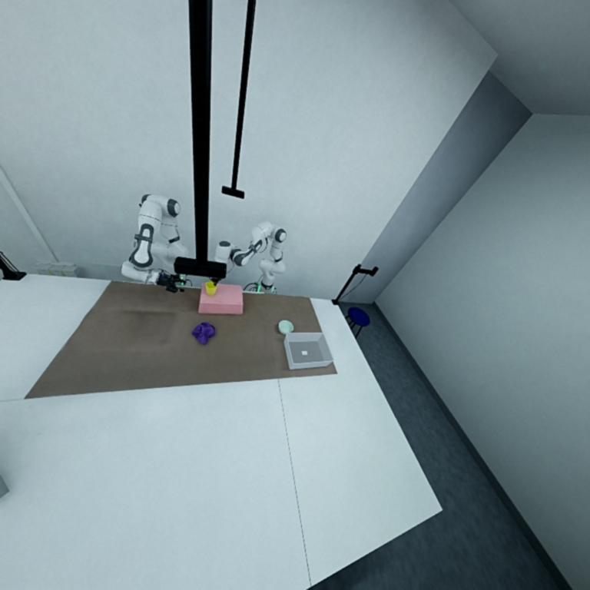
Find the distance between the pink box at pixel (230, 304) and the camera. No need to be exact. around 140 centimetres
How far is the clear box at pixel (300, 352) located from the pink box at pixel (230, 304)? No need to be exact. around 64 centimetres
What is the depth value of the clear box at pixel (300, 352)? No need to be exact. around 140 centimetres
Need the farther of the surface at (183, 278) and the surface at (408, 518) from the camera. the surface at (183, 278)
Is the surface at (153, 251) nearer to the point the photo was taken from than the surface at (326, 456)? nope
